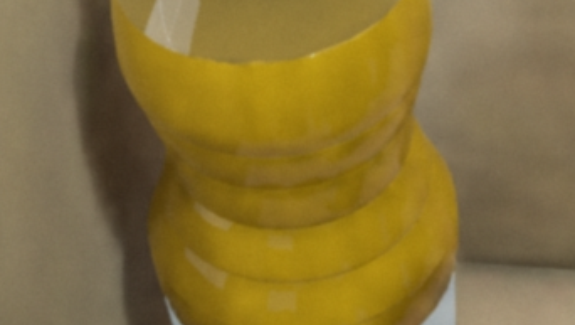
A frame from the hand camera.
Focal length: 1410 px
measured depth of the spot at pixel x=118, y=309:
30.7 cm
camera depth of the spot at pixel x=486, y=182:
36.1 cm
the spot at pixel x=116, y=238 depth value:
30.2 cm
